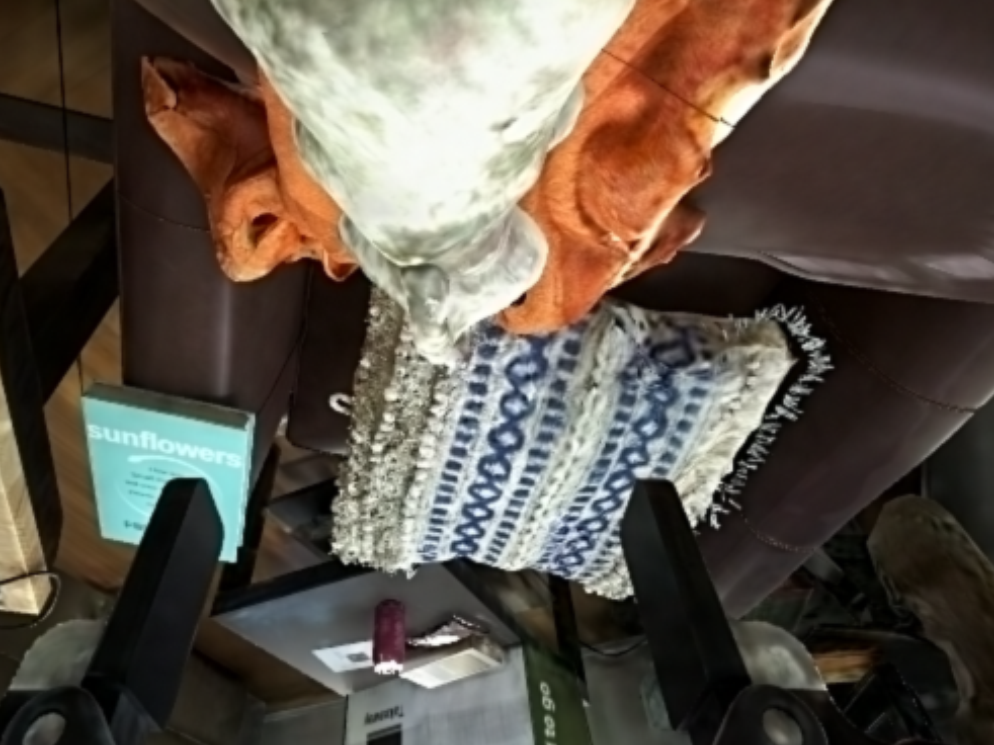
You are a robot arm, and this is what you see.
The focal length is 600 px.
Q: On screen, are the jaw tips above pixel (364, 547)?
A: yes
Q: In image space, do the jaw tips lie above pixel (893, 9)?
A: no
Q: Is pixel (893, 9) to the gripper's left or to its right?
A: right
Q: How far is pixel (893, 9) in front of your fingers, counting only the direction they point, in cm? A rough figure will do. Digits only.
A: 15
